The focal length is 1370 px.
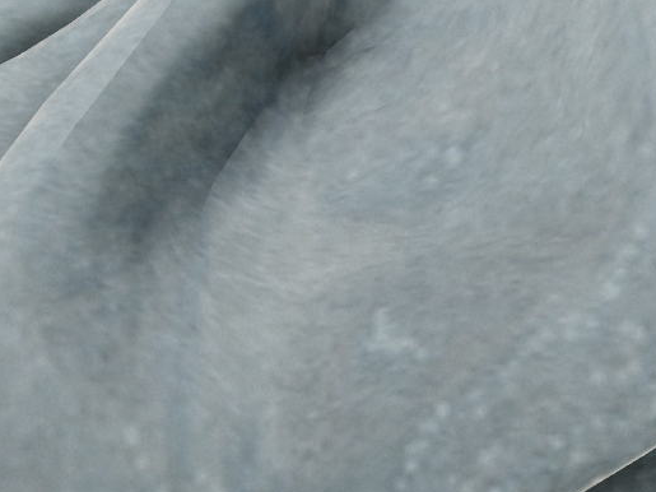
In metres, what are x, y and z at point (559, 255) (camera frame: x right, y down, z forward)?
(0.018, 0.001, 0.109)

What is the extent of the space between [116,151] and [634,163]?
4.4cm

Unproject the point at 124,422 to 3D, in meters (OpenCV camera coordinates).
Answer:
(-0.015, 0.013, 0.105)

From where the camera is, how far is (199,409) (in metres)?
0.11

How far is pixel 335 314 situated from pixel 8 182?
2.9cm

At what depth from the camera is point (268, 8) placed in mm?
133

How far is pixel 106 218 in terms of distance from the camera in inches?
4.60

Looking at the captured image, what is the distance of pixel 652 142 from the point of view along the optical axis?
0.11 metres

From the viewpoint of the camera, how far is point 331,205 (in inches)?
5.09

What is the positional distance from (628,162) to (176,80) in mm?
41

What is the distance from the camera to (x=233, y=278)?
0.12 m

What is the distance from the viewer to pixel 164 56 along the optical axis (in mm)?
122

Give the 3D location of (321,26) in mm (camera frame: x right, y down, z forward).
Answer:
(-1, -24, 148)

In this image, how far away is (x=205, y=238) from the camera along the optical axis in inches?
5.00

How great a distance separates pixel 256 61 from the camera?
14.0cm
